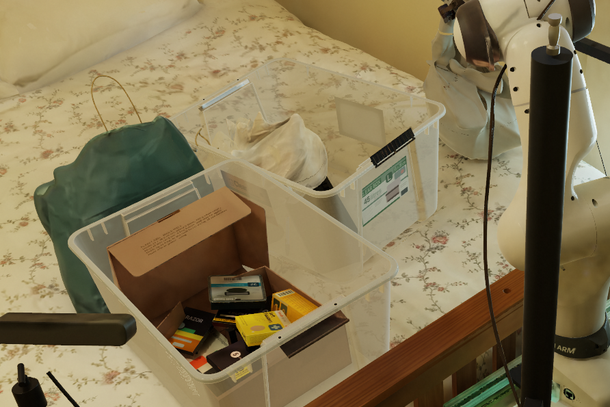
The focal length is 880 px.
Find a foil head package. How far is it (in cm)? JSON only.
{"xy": [235, 292], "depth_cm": 170.2}
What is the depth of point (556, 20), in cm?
77.0
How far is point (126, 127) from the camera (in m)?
1.71
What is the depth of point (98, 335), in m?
1.04
